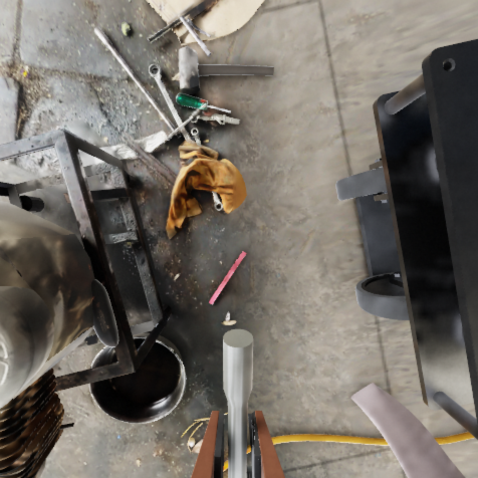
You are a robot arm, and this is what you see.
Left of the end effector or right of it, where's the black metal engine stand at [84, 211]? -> left
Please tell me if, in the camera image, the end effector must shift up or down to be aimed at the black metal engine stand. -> up
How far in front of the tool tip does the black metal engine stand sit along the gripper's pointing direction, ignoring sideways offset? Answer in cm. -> 22.3 centimetres
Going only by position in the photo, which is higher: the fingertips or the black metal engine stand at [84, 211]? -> the black metal engine stand at [84, 211]
